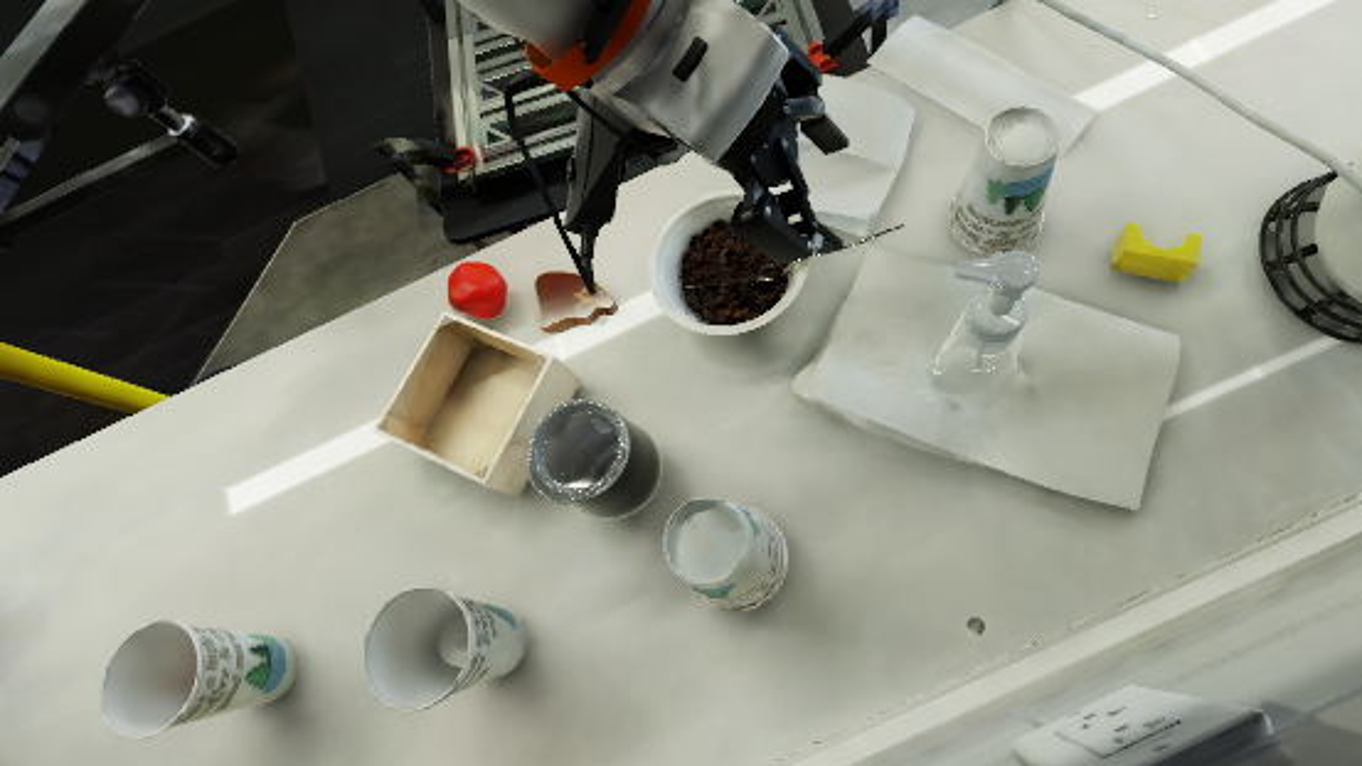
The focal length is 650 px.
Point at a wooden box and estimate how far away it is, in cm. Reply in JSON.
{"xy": [466, 397], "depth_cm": 67.3}
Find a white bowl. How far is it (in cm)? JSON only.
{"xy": [715, 203], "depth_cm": 64.2}
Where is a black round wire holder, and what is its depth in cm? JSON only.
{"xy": [1284, 213], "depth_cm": 57.8}
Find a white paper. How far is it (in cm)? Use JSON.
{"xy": [974, 75], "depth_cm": 69.1}
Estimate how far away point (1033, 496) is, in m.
0.561
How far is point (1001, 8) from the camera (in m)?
0.721
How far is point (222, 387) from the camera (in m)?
0.731
